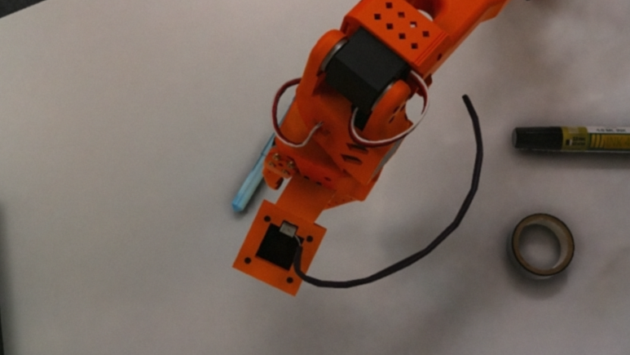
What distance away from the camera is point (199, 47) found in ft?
2.17

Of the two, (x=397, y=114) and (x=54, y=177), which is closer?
(x=397, y=114)

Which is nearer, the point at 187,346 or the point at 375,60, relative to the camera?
the point at 375,60

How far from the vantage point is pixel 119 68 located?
2.152 feet

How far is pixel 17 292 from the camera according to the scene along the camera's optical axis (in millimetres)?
612

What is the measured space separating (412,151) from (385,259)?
88 mm

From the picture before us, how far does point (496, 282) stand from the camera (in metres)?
0.62

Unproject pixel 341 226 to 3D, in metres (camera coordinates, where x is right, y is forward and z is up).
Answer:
(0.020, 0.629, -0.037)

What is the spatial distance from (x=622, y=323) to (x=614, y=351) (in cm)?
2.1

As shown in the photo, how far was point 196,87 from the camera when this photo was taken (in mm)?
653

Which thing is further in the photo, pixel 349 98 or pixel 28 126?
pixel 28 126

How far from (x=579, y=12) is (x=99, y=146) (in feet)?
1.32

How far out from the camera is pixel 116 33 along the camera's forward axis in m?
0.66

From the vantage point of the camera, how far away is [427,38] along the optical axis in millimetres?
423

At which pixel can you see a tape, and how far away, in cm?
(516, 258), 60.8 cm

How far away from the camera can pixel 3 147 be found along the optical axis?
0.64 meters

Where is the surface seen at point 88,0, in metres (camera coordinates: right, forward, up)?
(-0.185, 0.669, 0.144)

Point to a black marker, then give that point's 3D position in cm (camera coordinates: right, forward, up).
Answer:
[618, 141], at (23.3, 63.0, 2.8)

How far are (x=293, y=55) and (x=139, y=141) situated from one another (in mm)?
140
